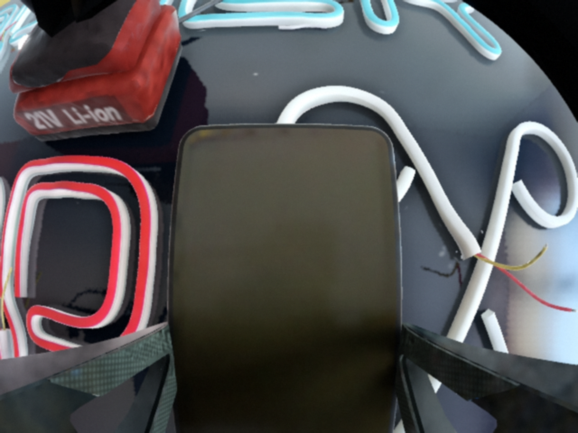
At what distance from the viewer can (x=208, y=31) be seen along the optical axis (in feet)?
0.533

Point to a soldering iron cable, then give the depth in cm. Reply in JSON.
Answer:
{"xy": [184, 18], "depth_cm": 15.2}

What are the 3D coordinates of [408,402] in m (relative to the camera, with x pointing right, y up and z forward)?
(0.037, -0.057, 0.073)

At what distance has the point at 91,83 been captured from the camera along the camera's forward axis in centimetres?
10.2

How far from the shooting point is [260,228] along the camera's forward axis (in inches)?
3.74

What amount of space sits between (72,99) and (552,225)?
0.266 m

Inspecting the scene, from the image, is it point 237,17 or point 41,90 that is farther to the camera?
point 237,17

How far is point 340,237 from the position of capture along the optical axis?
95mm

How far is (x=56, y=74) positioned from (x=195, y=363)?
0.134 m

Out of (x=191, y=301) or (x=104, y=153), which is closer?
(x=191, y=301)

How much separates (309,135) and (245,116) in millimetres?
59

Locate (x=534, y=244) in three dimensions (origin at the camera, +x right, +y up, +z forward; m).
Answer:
(0.144, -0.017, 0.131)

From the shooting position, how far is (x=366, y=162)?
100mm

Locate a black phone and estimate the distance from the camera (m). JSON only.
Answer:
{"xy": [300, 234], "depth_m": 0.095}

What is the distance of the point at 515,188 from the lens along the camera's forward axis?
133mm

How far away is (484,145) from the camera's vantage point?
0.144m

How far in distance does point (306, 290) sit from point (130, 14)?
0.128 meters

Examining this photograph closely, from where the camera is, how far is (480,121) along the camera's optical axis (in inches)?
5.82

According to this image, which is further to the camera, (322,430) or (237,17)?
(237,17)
